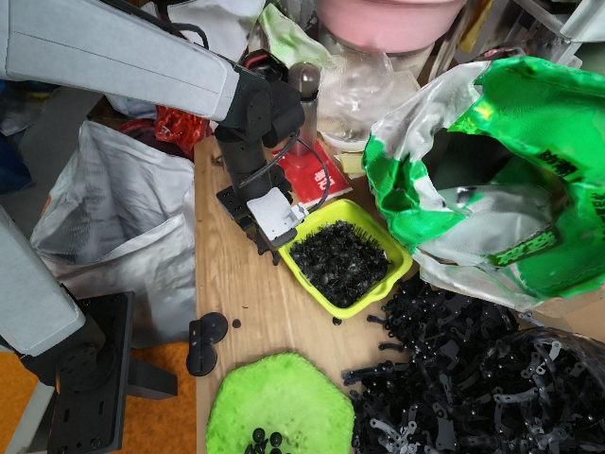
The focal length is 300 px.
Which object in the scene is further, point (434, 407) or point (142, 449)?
point (142, 449)

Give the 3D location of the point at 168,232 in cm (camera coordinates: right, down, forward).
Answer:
(-25.6, 1.0, 56.7)

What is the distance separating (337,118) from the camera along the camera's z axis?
0.679 meters

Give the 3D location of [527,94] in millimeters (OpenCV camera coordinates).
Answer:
(250, -147, 328)

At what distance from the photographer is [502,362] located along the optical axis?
37.7 cm

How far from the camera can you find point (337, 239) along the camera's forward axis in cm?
53.9

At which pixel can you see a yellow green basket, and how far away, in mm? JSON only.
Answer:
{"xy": [320, 216], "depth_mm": 534}

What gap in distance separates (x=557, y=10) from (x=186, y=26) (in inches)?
21.99

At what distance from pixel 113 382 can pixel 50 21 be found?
0.413 metres

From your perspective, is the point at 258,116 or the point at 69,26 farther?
the point at 258,116

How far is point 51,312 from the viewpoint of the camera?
10.66 inches

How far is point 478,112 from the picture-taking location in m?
0.330

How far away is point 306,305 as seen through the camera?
498 mm

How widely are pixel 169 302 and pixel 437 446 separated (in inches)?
23.33

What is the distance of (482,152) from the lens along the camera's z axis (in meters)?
0.544

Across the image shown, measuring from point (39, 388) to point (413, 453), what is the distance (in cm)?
67.7

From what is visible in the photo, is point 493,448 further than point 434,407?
No

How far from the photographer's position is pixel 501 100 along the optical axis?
0.325 meters
